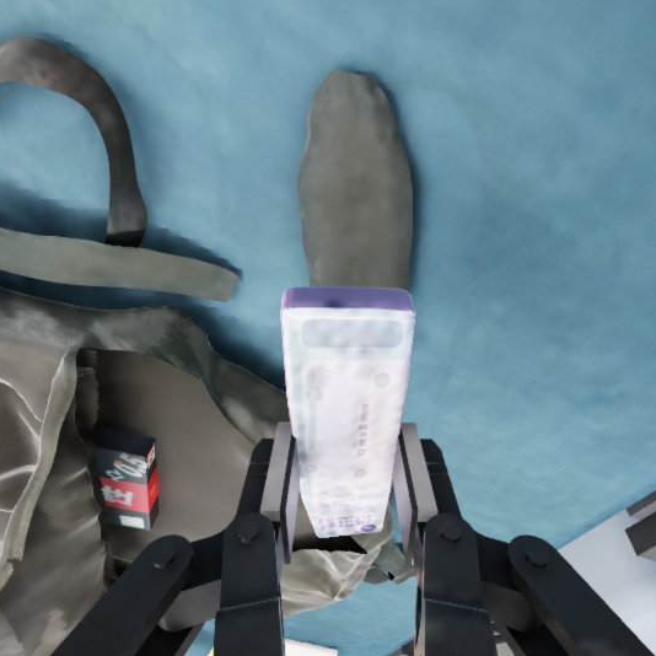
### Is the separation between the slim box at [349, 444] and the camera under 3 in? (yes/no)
No

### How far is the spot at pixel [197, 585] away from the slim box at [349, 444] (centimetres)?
5.7 cm

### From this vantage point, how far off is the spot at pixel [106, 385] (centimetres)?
25.3 cm

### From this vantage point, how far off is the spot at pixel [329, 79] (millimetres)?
149 mm

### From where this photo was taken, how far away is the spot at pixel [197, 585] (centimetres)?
9.6 cm

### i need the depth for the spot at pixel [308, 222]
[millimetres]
181 mm

